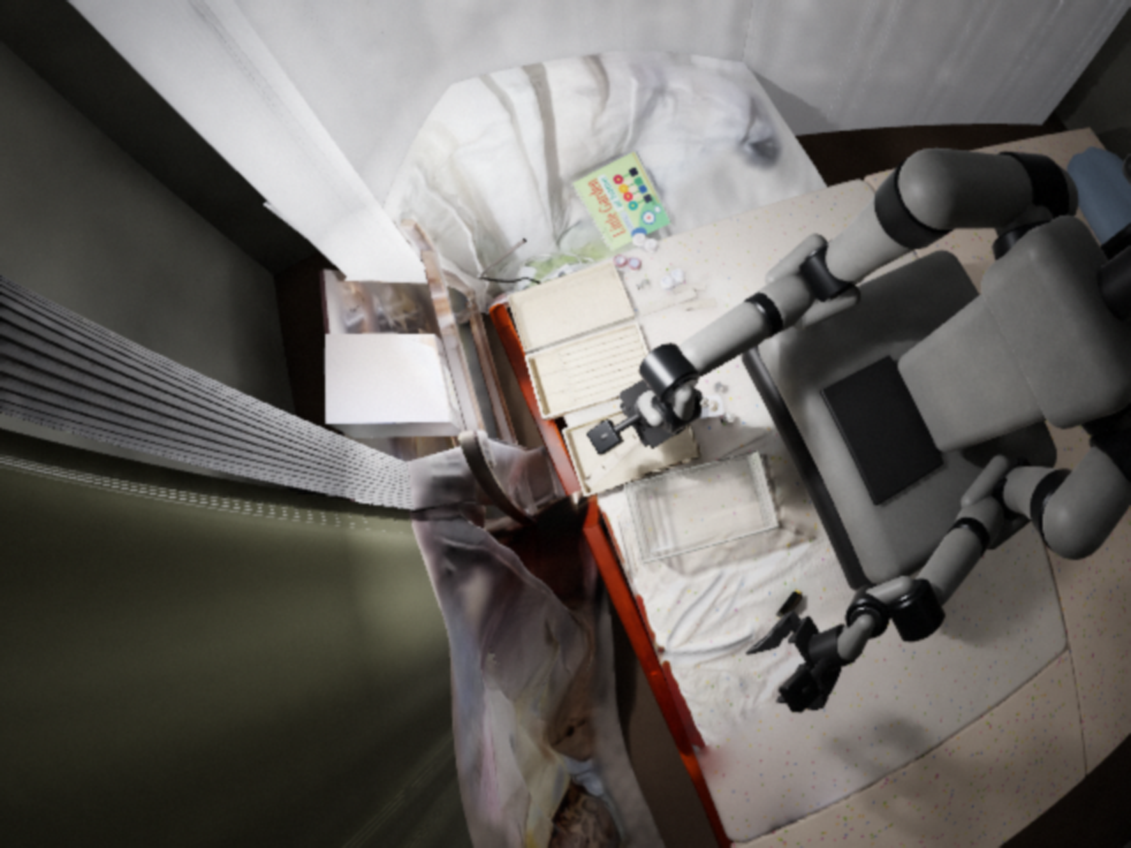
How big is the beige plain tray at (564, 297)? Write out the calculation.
True span: about 22.5 cm
Edge pixels: (516, 325), (623, 289)
Span in the image = sqrt((623 - 516)^2 + (325 - 289)^2) = 113 px
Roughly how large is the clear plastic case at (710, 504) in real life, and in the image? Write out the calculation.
True span: about 24.2 cm
Edge pixels: (633, 524), (770, 489)
Span in the image = sqrt((770 - 633)^2 + (524 - 489)^2) = 141 px
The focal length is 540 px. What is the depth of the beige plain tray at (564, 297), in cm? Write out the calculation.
Distance from the camera = focal length * true span / span in the image = 540 * 22.5 / 113 = 107.5 cm
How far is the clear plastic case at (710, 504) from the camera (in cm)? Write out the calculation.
Distance from the camera = focal length * true span / span in the image = 540 * 24.2 / 141 = 92.7 cm
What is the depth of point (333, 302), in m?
0.806
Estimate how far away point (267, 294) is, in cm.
171.2
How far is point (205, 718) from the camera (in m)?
0.236
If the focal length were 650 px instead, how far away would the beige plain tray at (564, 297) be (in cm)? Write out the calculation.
Distance from the camera = focal length * true span / span in the image = 650 * 22.5 / 113 = 129.4 cm
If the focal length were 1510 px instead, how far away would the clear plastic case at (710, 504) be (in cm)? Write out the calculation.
Distance from the camera = focal length * true span / span in the image = 1510 * 24.2 / 141 = 259.2 cm
